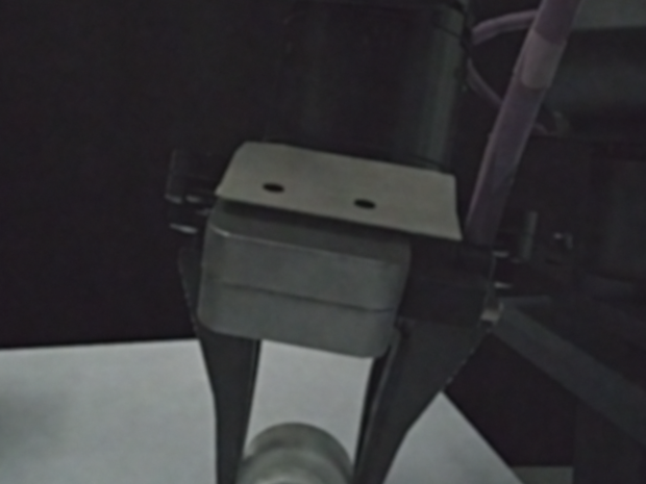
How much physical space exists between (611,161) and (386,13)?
16.5 centimetres

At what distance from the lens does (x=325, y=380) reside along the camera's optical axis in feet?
1.355

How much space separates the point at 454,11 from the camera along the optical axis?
24.8 cm

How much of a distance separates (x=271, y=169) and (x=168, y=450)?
0.176m

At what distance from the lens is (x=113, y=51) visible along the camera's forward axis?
132.0 cm

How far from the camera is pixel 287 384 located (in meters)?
0.407

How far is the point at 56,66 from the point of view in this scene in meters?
1.311

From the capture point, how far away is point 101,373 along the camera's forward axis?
0.420 metres

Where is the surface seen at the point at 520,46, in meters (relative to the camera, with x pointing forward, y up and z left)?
(1.484, 0.327, -0.328)

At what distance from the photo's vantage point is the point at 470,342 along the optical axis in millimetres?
234

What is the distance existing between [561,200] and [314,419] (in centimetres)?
123.7

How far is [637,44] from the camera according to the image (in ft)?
1.082

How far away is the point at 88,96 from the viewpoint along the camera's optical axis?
132.4 cm

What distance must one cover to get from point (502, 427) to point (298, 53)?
4.782ft

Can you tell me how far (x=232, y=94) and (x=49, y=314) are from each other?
1.548 feet

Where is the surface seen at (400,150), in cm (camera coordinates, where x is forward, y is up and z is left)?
(24.1, 2.5, -2.1)

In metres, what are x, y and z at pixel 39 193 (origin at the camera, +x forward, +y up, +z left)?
(1.334, 0.078, 0.455)
